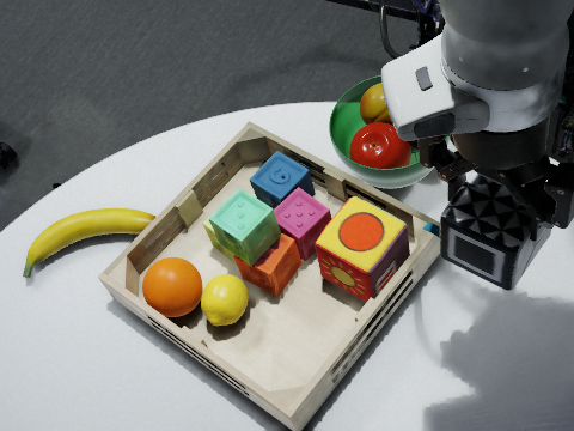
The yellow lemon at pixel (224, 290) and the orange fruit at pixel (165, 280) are 2.7 inches apart.
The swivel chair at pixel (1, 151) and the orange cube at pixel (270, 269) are 56.4 inches apart.
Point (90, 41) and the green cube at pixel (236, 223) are 66.4 inches apart.
